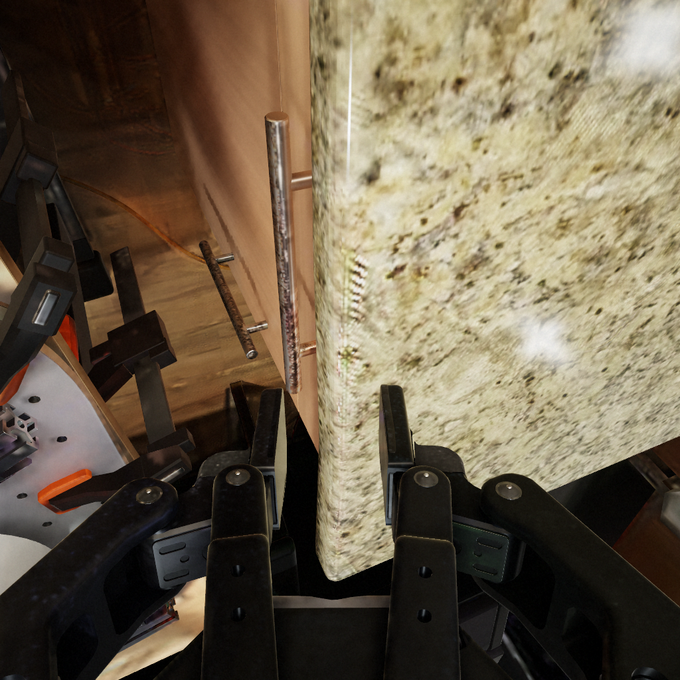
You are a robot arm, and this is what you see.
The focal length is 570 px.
Q1. Let me check the distance from pixel (435, 655) to pixel (580, 256).
Options: 53.4 cm | 26.3 cm
A1. 26.3 cm

Q2. camera to pixel (325, 513) longer than camera to pixel (411, 483)?
Options: No | Yes
A2. Yes

Q3. what is distance of pixel (8, 115) to the camera
Options: 24.8 cm | 39.1 cm
A3. 39.1 cm

Q4. distance camera pixel (390, 541)
Options: 22.6 cm | 45.9 cm
A4. 45.9 cm

Q5. Can you tell if pixel (580, 256) is closer to the camera than pixel (360, 91)?
Options: Yes | No
A5. No

Q6. How far into the scene is pixel (435, 655), counting from the camera?
Options: 8.9 cm | 4.8 cm
A6. 8.9 cm

